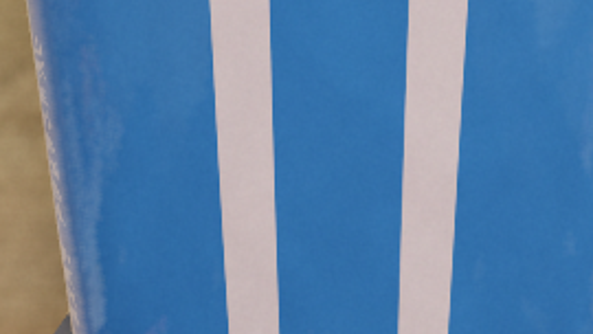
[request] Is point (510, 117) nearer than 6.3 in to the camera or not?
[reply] Yes.
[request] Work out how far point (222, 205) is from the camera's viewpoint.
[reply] Around 4.1 in.
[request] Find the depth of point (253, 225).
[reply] Estimated at 4.1 in.
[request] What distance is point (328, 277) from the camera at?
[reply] Looks like 4.2 in.
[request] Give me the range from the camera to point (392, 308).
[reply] 4.3 in, roughly.
